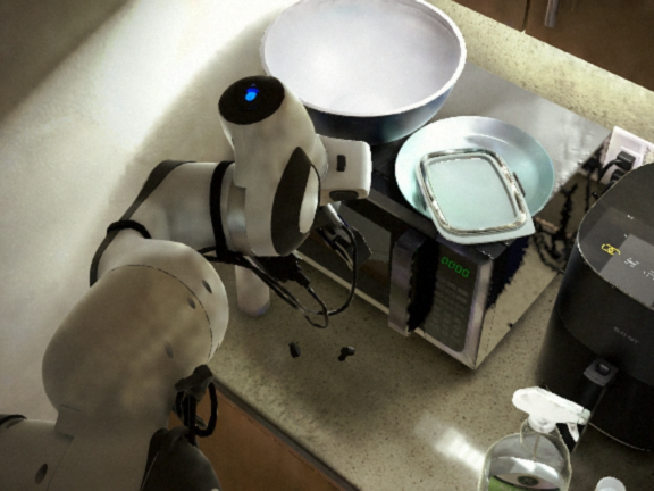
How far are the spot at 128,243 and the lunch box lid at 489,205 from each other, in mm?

641

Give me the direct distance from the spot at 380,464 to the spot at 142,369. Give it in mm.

793

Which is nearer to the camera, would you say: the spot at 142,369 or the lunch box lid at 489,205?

spot at 142,369

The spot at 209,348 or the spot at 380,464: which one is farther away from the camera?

spot at 380,464

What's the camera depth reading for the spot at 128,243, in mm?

873

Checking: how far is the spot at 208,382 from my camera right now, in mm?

739

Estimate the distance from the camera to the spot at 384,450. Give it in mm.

1463

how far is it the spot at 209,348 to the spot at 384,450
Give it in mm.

720

